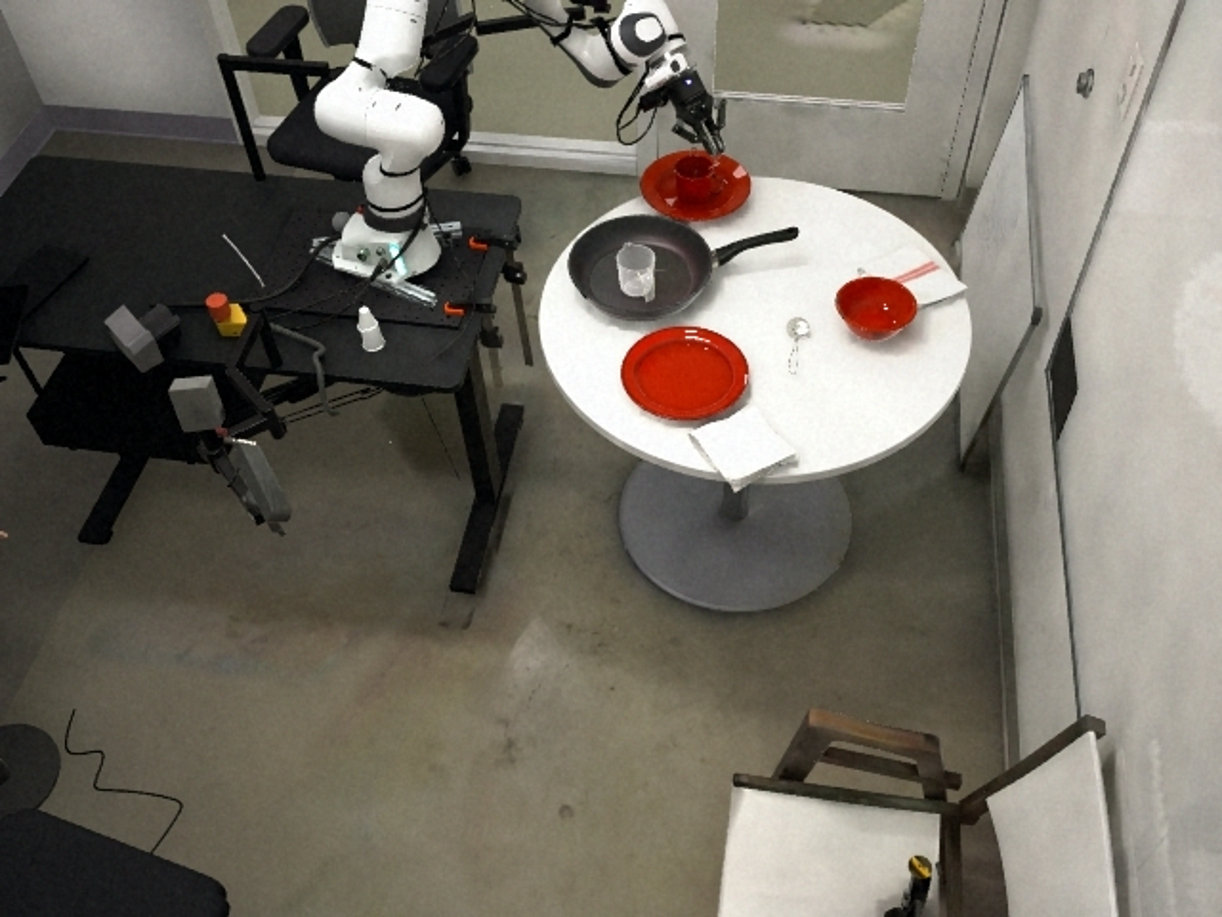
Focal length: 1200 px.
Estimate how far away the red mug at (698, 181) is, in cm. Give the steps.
Actual span: about 11.6 cm
Opposite edges: (697, 154), (700, 204)
Span in pixels = sqrt((700 - 697)^2 + (204 - 154)^2) = 50 px
Depth = focal length * actual span / span in pixels = 1200 * 11.6 / 50 = 278.4 cm
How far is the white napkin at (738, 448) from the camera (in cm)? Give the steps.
Actual span: about 14.4 cm
Opposite edges: (708, 464), (773, 430)
Span in pixels = sqrt((773 - 708)^2 + (464 - 430)^2) = 73 px
Depth = focal length * actual span / span in pixels = 1200 * 14.4 / 73 = 236.7 cm
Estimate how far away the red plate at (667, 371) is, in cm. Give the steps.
Actual span: about 25.6 cm
Opposite edges: (621, 373), (747, 373)
Span in pixels = 747 - 621 = 126 px
Depth = focal length * actual span / span in pixels = 1200 * 25.6 / 126 = 243.8 cm
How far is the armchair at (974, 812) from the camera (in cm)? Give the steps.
Actual span: about 65.7 cm
Opposite edges: (729, 812), (1107, 812)
Span in pixels = 1107 - 729 = 378 px
Depth = focal length * actual span / span in pixels = 1200 * 65.7 / 378 = 208.6 cm
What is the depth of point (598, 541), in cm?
308.9
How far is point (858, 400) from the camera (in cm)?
239.1
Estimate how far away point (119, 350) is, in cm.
243.3
